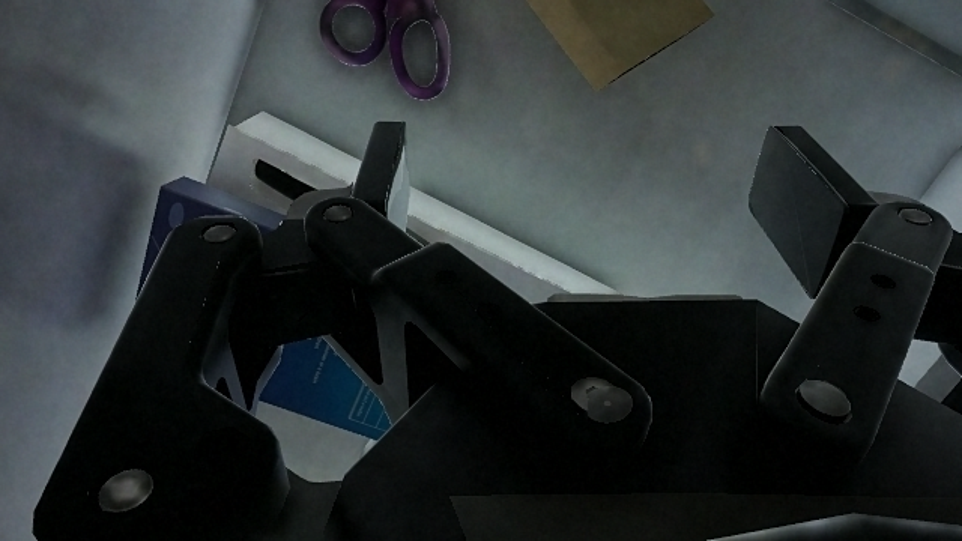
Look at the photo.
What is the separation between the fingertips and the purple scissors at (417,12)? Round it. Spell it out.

Six inches.

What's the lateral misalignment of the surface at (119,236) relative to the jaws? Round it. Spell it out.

Seven inches to the left.

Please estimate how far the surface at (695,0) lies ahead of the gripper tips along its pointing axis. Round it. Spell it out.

Five inches.

